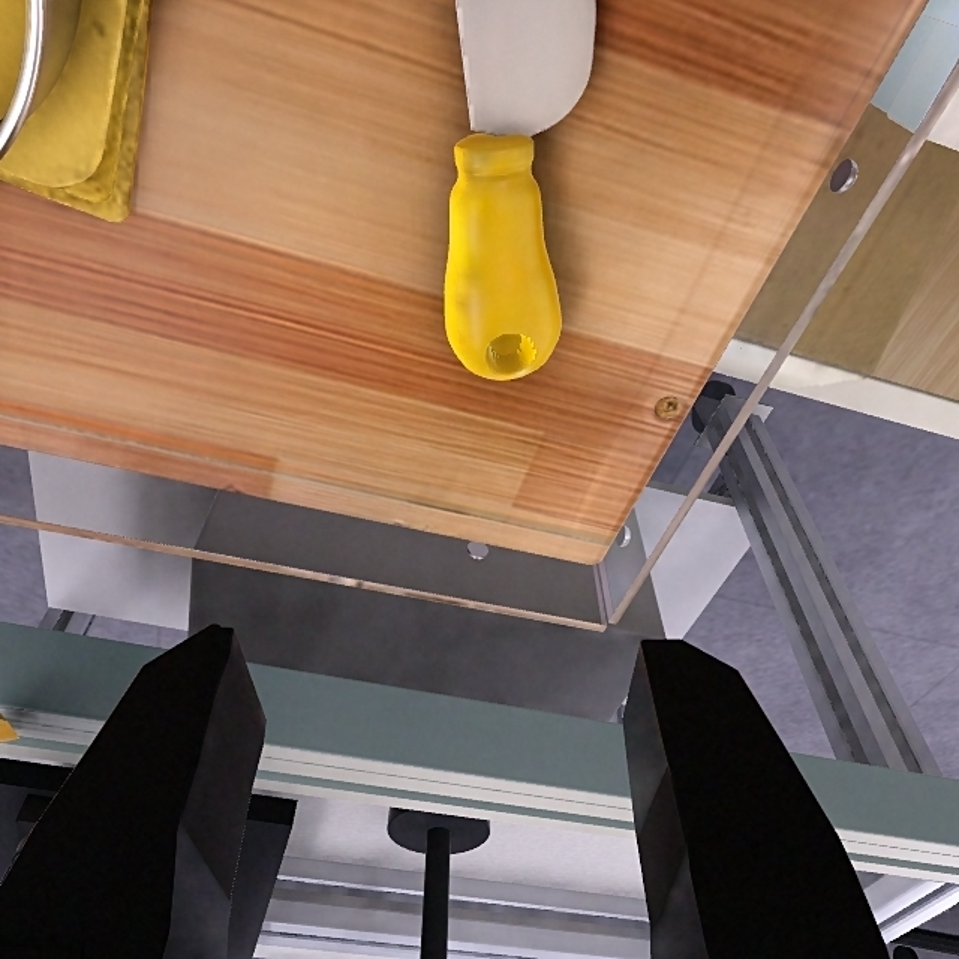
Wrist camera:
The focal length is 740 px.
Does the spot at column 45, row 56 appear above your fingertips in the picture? Yes.
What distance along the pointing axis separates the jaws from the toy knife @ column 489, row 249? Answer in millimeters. The toy knife @ column 489, row 249: 92 millimeters.
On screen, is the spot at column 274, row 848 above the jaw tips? No.
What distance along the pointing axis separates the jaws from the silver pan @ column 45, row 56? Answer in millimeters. The silver pan @ column 45, row 56: 83 millimeters.
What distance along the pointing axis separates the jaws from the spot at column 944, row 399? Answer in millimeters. The spot at column 944, row 399: 188 millimeters.
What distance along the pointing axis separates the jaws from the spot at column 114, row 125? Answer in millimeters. The spot at column 114, row 125: 104 millimeters.
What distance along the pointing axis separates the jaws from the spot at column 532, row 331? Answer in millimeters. The spot at column 532, row 331: 90 millimeters.
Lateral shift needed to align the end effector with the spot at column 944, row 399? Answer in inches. 7.6 inches right or so.
